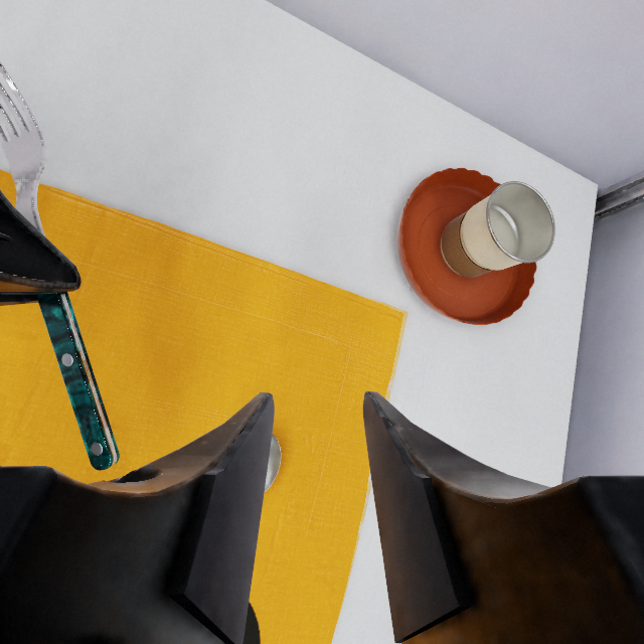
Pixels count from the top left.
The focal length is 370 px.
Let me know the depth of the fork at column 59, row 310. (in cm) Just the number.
18.2
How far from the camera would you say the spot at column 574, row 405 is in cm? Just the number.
50.4
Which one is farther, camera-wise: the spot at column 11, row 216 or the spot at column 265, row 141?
spot at column 265, row 141
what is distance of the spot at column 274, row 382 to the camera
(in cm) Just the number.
34.0
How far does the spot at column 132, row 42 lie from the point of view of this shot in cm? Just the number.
34.4
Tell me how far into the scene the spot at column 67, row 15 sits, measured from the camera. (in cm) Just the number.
33.0
